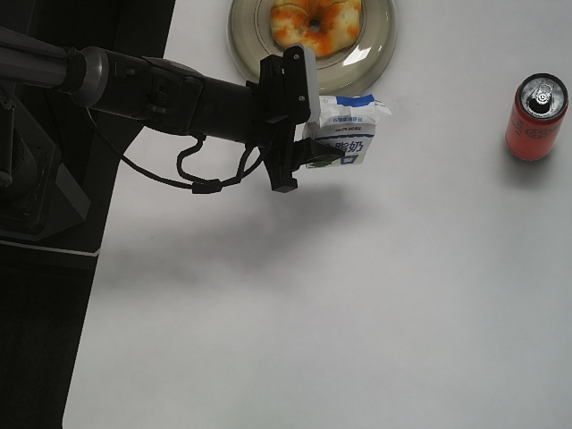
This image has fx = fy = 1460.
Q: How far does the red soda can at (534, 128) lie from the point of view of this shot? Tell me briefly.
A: From the viewpoint of this photo, the red soda can at (534, 128) is 1.59 m away.
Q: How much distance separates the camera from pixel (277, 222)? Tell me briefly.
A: From the lens, pixel (277, 222) is about 1.70 m away.
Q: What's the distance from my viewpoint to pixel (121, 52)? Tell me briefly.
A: The camera is separated from pixel (121, 52) by 2.36 m.
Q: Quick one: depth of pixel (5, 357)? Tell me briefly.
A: In camera coordinates, pixel (5, 357) has a depth of 2.45 m.
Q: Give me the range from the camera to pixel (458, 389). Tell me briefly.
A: In this image, the depth of pixel (458, 389) is roughly 1.64 m.
